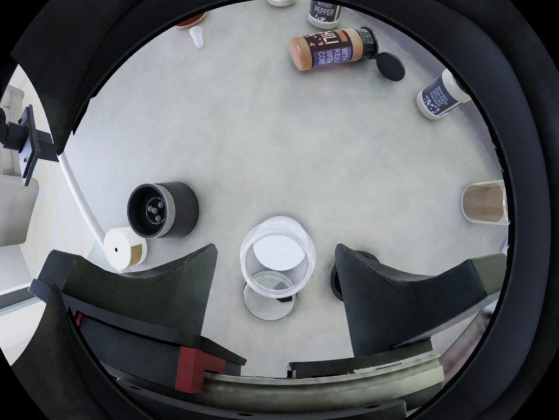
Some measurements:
The short white cylinder located at 130,249 is how far from the camera in inches? Return JSON.
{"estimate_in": 7.4}
Depth to the dark grey cylinder located at 169,205, please. I need it in inches. Return JSON.
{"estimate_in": 6.6}
From the camera, how far is the spot at 348,100 in inches? Return JSON.
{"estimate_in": 8.2}
what is the distance from camera to the black capped spice jar located at 446,87 minus the distance to the spot at 389,295
I need it in inches. Return JSON.
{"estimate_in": 2.9}
The spot at 182,100: less than 5 in from camera? Return JSON.
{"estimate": false}
How far away does the spot at 284,350 sit from the point where this was shot in inches? Return JSON.
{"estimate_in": 8.5}
How far from the camera would you say the spot at 459,138 is in inches? Return JSON.
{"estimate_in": 8.0}
